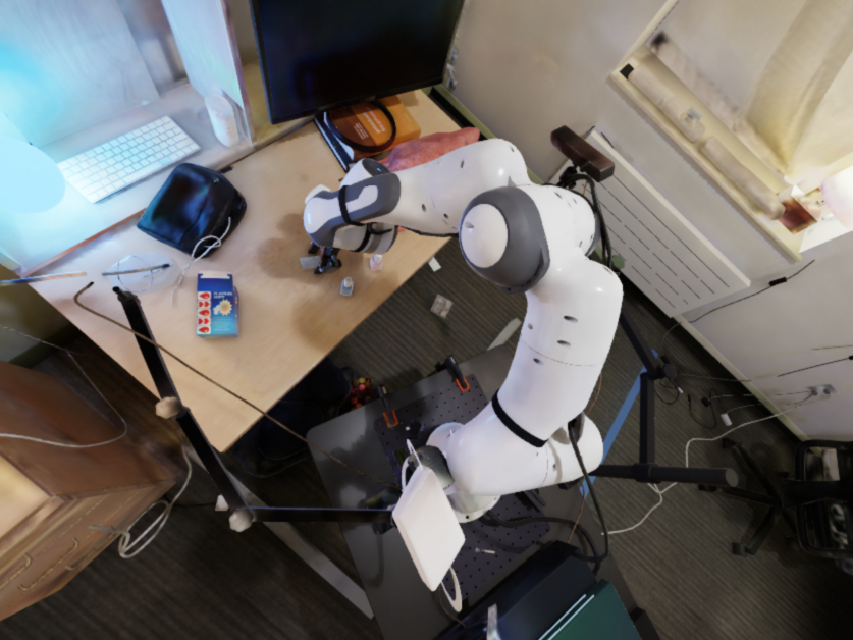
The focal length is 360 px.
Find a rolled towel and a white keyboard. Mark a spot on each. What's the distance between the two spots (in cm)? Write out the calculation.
Rolled towel: pixel (747, 181), depth: about 166.4 cm
White keyboard: pixel (86, 172), depth: about 81.7 cm
Gap in the image plane: about 227.3 cm
Depth gap = 166.4 - 81.7 = 84.7 cm
Total distance = sqrt(gap in the image plane^2 + depth gap^2) = sqrt(227.3^2 + 84.7^2) = 242.6 cm
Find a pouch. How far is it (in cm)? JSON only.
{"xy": [179, 205], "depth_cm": 83.5}
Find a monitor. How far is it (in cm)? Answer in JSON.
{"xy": [396, 7], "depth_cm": 81.2}
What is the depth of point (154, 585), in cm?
121.5
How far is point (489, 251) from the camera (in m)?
0.383
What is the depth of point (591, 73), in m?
1.724
